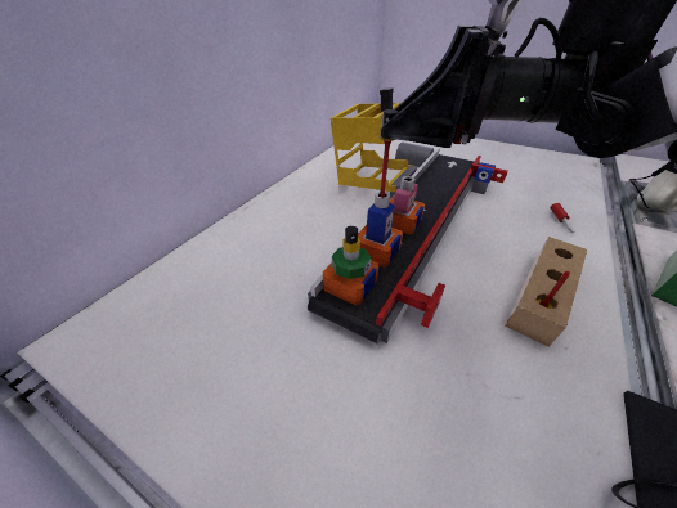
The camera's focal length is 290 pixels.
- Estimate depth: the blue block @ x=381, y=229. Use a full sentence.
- The camera sees the blue block @ x=381, y=229 at a depth of 17.3 inches.
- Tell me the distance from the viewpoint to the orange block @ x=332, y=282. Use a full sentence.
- The orange block @ x=332, y=282 appears at a camera distance of 15.7 inches.
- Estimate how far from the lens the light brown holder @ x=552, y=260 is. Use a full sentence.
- Along the camera's viewing axis, the light brown holder @ x=552, y=260 is 17.5 inches out.
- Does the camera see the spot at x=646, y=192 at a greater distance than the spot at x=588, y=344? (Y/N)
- Y
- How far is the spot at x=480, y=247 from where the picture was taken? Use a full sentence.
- Seen from the camera, the spot at x=480, y=247 lies at a depth of 21.3 inches.
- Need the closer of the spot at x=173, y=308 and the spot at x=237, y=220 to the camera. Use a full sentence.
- Between the spot at x=173, y=308 and the spot at x=237, y=220, the one more in the foreground is the spot at x=173, y=308.
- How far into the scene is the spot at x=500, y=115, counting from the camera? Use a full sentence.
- From the viewpoint of this photo, the spot at x=500, y=115 is 12.6 inches away.
